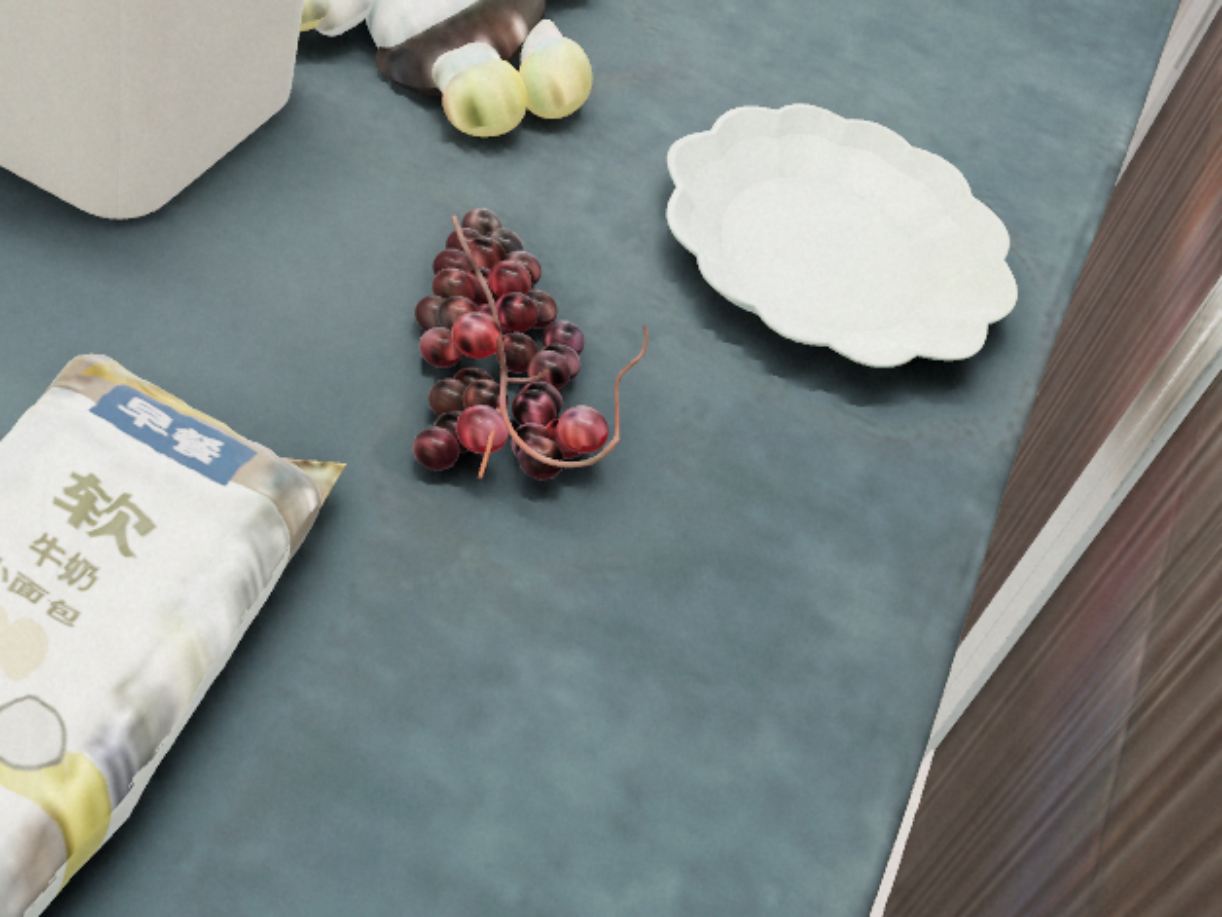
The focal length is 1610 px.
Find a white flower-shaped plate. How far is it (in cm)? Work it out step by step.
Pixel: (792, 256)
Endpoints: (671, 177), (1017, 292)
Apparent size = sqrt((1017 - 671)^2 + (292 - 177)^2) = 365 px
Physical size ≈ 17.1 cm
Distance = focal length * physical size / apparent size = 1610 * 17.1 / 365 = 75.4 cm
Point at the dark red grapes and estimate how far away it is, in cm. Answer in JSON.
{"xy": [487, 265], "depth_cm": 68.5}
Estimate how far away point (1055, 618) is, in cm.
113.9
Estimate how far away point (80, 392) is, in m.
0.553
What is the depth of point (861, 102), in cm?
86.7
